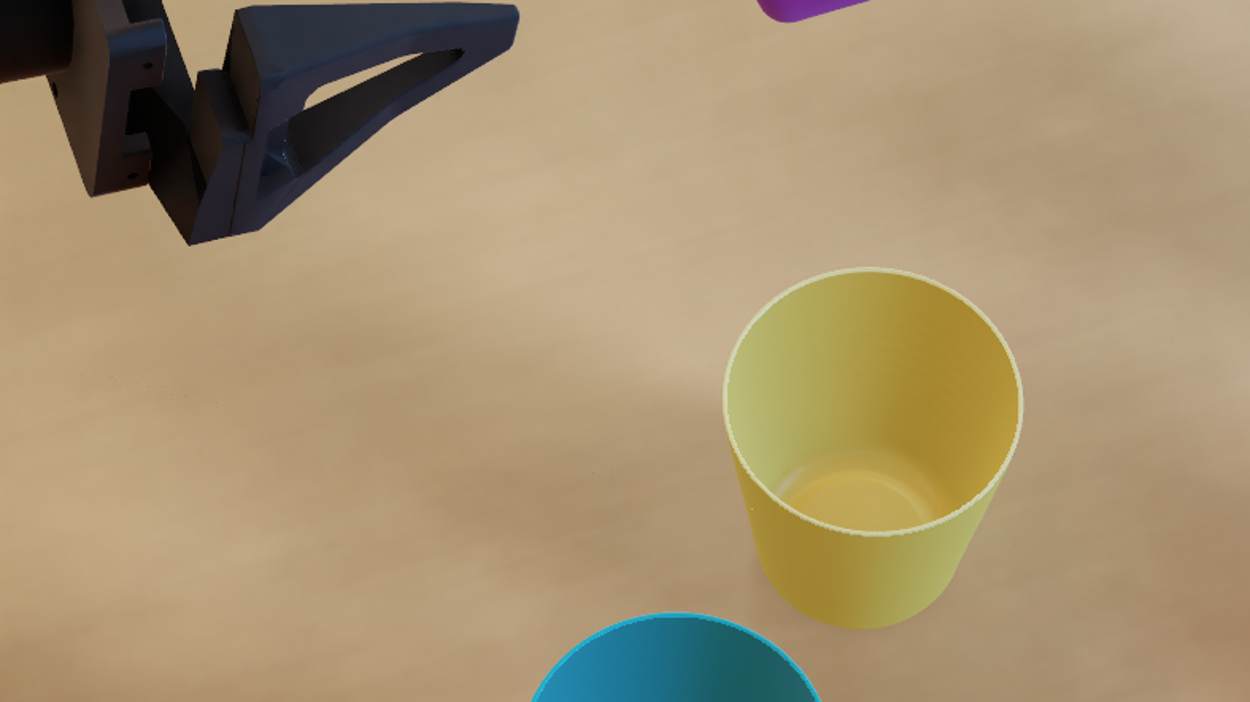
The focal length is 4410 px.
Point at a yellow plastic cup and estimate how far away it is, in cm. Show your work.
Position in the image: (850, 537)
Endpoints: (778, 592), (933, 281)
Apparent size = √((933 − 778)² + (592 − 281)²) = 347 px
Actual size ≈ 9.6 cm
Depth = focal length × actual size ÷ apparent size = 4410 × 9.6 ÷ 347 = 122.0 cm
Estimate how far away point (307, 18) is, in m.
0.990
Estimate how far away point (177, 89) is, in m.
1.024
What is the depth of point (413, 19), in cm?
100.8
